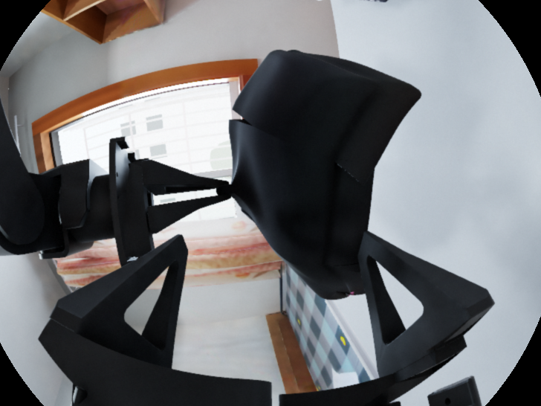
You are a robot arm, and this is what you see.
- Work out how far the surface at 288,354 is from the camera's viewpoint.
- Roughly 121.2 cm.
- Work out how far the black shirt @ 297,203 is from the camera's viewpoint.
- Roughly 10.0 cm.
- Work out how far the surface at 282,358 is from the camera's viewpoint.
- Roughly 119.7 cm.
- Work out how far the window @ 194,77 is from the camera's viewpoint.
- Roughly 90.2 cm.
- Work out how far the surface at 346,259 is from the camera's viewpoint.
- Roughly 11.4 cm.
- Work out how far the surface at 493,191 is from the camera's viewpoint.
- Roughly 10.5 cm.
